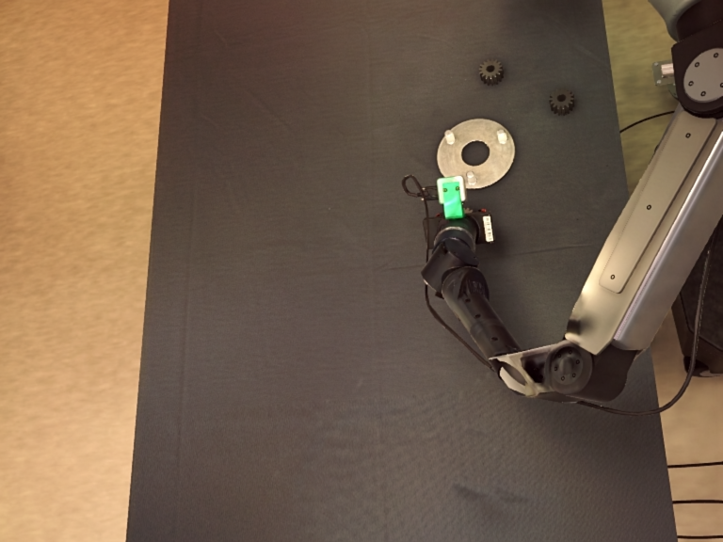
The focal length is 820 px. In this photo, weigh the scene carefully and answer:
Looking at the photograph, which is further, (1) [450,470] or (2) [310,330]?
(2) [310,330]

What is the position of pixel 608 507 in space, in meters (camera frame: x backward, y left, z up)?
(-1.206, -0.363, -0.347)

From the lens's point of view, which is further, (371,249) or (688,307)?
(688,307)

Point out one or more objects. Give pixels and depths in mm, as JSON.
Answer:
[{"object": "metal gear", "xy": [493, 71], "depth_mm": 1480}, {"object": "silver carrier plate", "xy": [503, 156], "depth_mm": 1437}]

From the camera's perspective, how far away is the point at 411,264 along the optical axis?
4.673ft

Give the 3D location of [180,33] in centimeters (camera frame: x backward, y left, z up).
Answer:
(-175.6, 38.7, 50.8)

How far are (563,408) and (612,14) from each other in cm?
164.2

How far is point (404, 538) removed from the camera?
1.272 m

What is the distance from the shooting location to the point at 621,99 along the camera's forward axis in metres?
2.396

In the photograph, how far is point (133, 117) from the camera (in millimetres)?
2893

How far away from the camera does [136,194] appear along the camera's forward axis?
2774 mm

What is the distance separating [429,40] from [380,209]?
1.166ft

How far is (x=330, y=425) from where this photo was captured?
136.7 cm

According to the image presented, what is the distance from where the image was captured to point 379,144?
152.5cm

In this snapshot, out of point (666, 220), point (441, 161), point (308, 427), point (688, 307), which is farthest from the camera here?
point (688, 307)

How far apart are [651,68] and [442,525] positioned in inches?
65.78

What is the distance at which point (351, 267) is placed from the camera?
145.5 cm

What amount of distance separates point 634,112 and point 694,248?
5.192 ft
